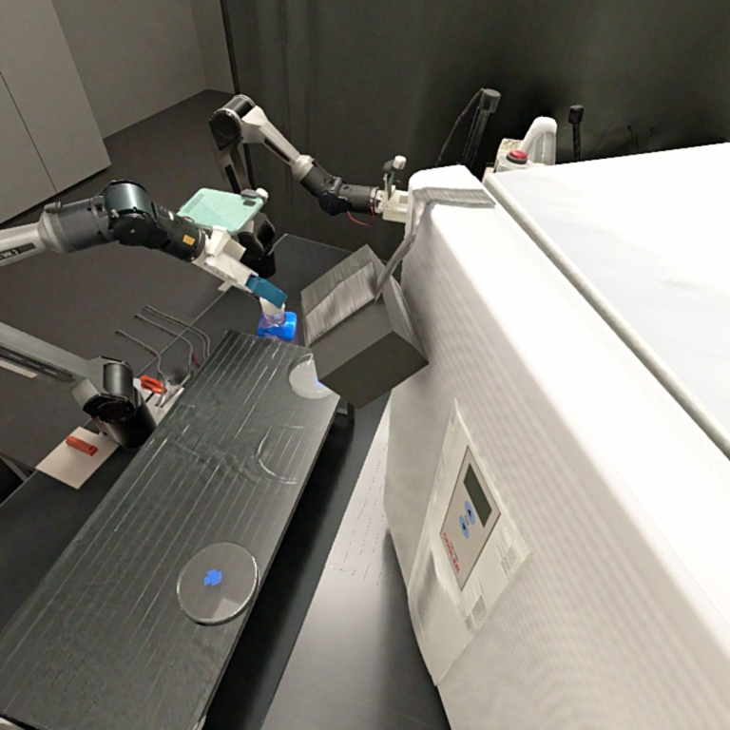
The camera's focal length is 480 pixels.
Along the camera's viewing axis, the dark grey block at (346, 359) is 290mm out.
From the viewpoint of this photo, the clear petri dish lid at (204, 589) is 558mm away.
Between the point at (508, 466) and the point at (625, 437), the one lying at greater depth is the point at (508, 466).
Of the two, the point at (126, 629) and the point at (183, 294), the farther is the point at (183, 294).
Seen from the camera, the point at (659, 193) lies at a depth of 280mm.
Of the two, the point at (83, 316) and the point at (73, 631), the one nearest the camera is the point at (73, 631).
